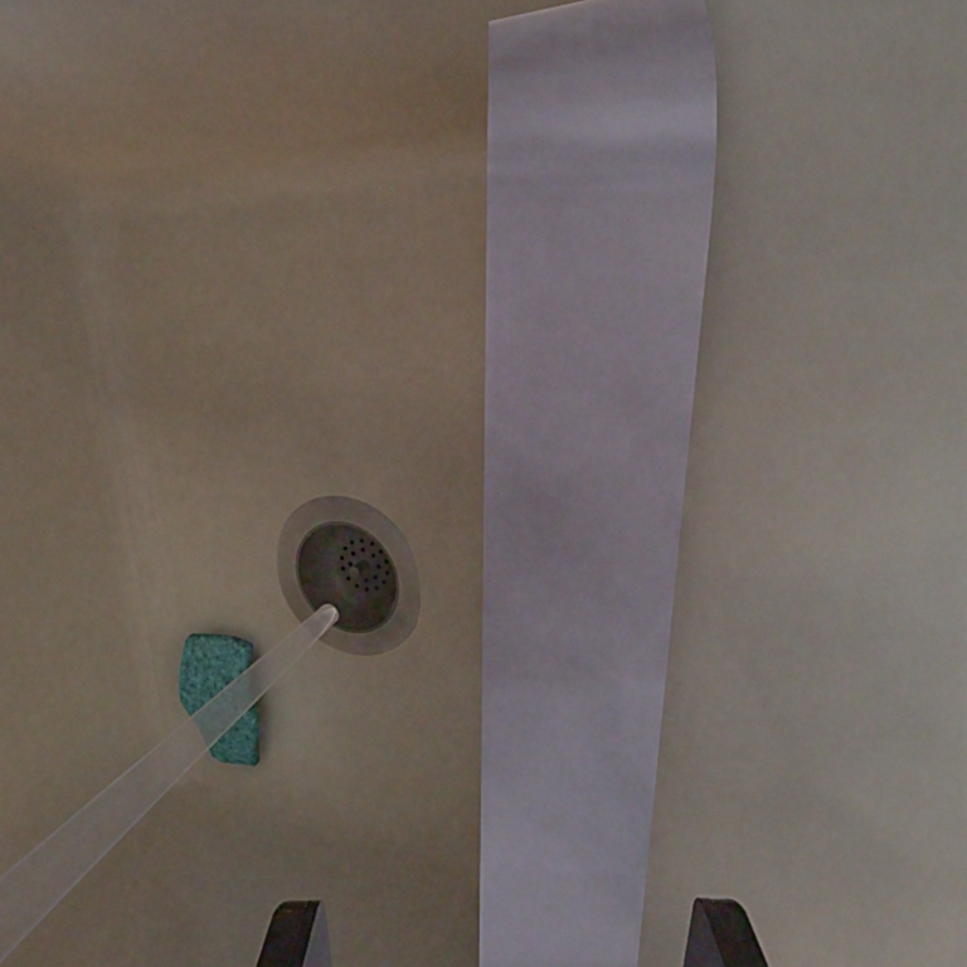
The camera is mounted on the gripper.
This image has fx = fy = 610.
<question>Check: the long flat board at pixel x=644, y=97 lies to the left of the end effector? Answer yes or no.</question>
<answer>No.</answer>
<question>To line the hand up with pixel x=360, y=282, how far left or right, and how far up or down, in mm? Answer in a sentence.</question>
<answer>Adjust 65 mm left and 96 mm up.</answer>
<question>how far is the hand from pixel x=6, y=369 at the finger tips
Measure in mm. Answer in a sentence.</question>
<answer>I estimate 365 mm.</answer>
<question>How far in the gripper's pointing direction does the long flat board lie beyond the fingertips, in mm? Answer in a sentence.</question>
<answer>It's 15 mm.</answer>
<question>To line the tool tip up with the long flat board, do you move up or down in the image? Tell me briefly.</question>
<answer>Up in the wrist-cam view.</answer>
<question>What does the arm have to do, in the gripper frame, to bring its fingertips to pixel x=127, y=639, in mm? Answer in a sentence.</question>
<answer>Move the gripper 238 mm left, 127 mm down and 276 mm forward.</answer>
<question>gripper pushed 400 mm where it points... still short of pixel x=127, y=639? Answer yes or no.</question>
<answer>No.</answer>
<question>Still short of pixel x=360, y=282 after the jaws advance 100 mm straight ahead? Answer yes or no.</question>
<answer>Yes.</answer>
